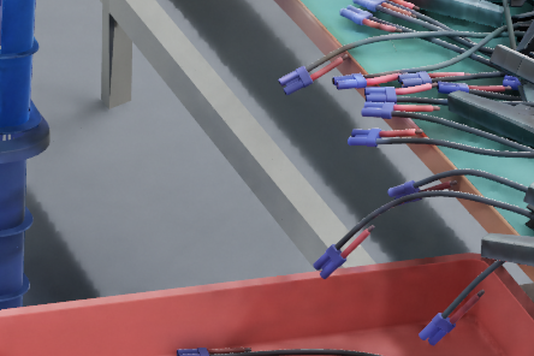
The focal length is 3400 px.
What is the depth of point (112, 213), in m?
4.620
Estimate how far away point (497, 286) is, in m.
3.214
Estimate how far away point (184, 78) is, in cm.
458.3
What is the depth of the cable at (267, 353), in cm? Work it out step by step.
Real size ≈ 17.9 cm
Edges: (177, 353), (369, 353)
Size in pixels = 369 − 177 = 192 px
Distance = focal length × real size / size in pixels = 3400 × 17.9 / 192 = 317.0 cm
